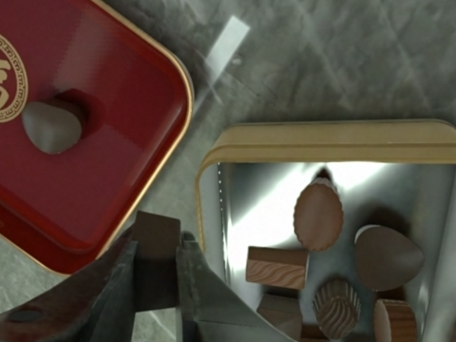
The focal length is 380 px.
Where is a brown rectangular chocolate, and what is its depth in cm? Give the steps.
Position in the image: (293, 271)
Edge pixels: (246, 263), (307, 271)
Size in pixels = √((307 − 246)² + (271 − 263)²) = 62 px
Physical size ≈ 3.3 cm
Distance = focal length × physical size ÷ size in pixels = 380 × 3.3 ÷ 62 = 20.2 cm
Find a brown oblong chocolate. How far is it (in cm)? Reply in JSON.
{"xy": [390, 323], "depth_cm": 19.9}
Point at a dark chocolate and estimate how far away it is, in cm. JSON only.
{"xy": [377, 259], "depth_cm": 19.2}
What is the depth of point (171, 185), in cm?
23.0
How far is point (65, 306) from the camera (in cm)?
7.5
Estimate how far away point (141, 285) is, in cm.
12.4
